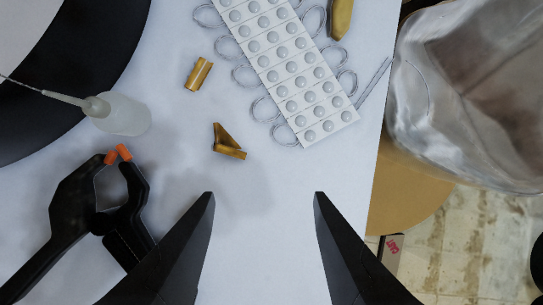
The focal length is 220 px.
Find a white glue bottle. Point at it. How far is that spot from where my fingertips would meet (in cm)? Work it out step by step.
Where the fingertips would meet: at (264, 198), depth ~ 11.6 cm
White glue bottle: at (135, 113), depth ~ 21.7 cm
Forward = object depth - fingertip depth = 21.7 - 11.6 = 10.1 cm
Right of the fingertips ~ -13.0 cm
Down from the fingertips ~ -6.2 cm
Distance = sqrt(forward**2 + right**2 + down**2) = sqrt(10.1**2 + (-13.0)**2 + (-6.2)**2) = 17.6 cm
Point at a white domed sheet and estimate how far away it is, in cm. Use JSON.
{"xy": [295, 52], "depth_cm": 26.0}
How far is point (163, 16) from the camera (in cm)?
25.5
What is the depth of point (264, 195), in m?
0.260
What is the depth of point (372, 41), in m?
0.271
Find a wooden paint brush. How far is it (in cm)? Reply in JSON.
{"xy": [341, 9], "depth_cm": 25.7}
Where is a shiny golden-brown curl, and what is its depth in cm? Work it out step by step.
Pixel: (200, 66)
Opposite edges: (190, 90), (206, 60)
Size in pixels = sqrt((206 - 190)**2 + (90 - 60)**2) = 34 px
Actual size ~ 3.8 cm
Distance from the camera = focal length * actual size / size in pixels = 220 * 3.8 / 34 = 24.6 cm
